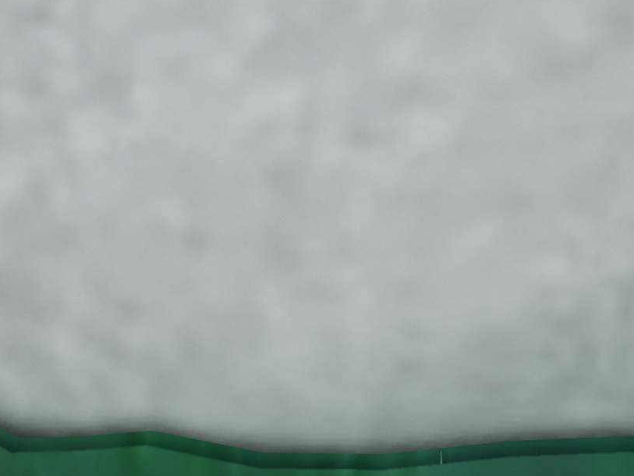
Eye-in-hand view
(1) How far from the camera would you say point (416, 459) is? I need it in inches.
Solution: 2.7 in.
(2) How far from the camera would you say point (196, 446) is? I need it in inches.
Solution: 2.8 in.
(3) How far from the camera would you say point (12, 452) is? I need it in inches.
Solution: 2.9 in.
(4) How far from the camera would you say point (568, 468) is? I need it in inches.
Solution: 2.6 in.
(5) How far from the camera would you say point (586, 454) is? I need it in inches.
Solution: 2.6 in.
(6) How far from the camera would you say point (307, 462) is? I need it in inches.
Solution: 2.8 in.
